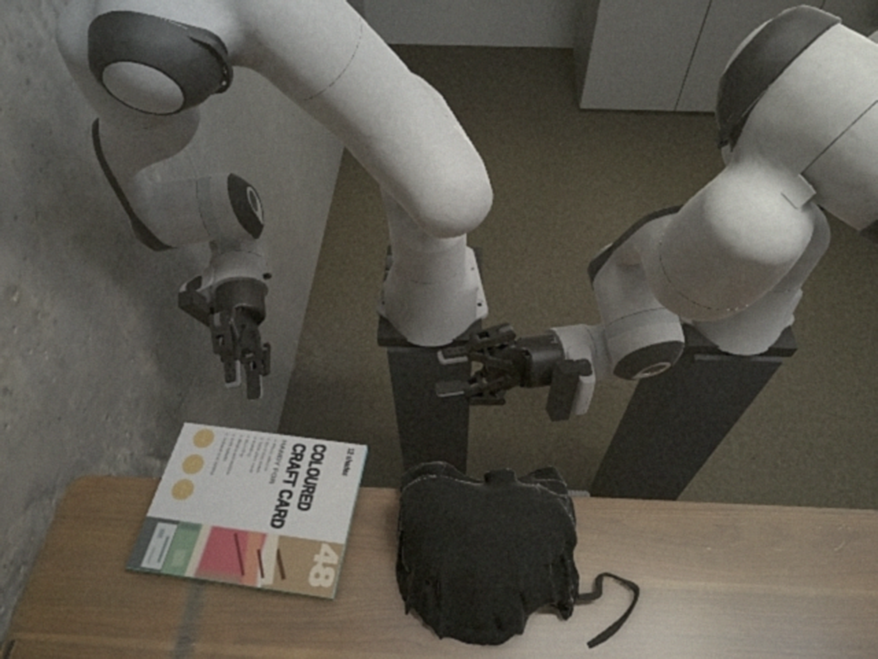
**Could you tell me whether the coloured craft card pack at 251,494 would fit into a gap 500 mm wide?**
Yes

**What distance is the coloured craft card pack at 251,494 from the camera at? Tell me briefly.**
About 909 mm from the camera.

